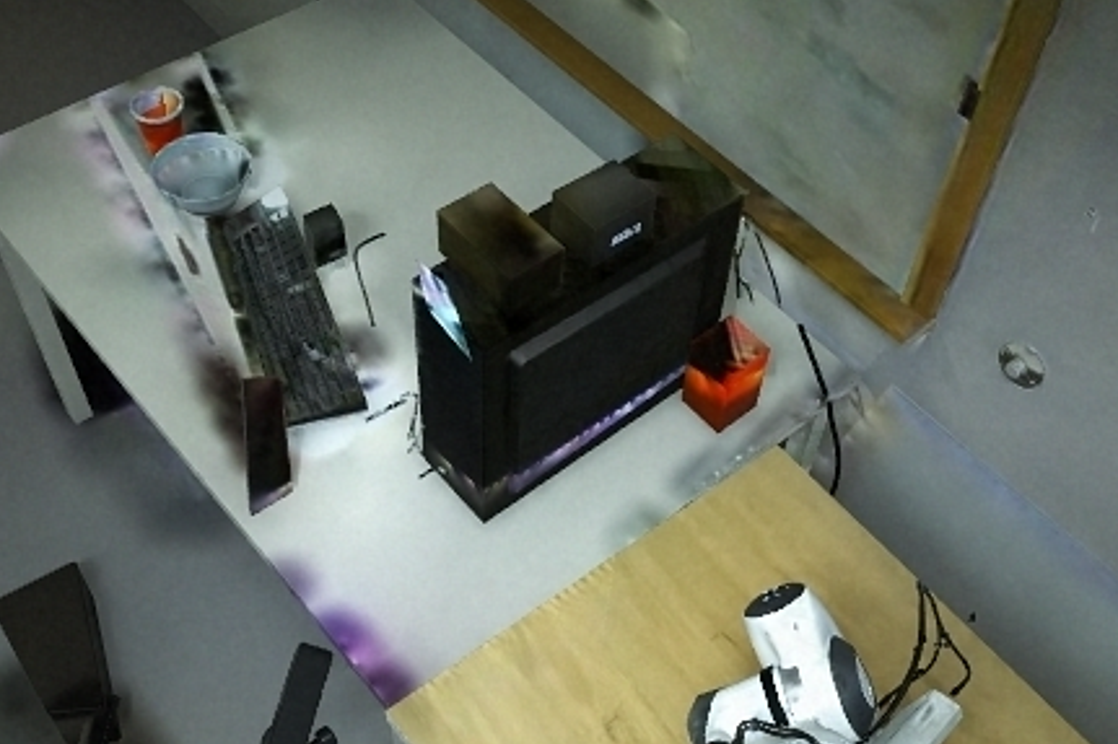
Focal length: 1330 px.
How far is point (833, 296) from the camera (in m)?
2.156
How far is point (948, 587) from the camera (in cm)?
232.1
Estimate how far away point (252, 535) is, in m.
1.894
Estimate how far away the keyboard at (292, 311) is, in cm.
206.9
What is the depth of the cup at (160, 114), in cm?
226.3
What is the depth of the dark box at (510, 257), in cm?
165.8
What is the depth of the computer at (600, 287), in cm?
184.3
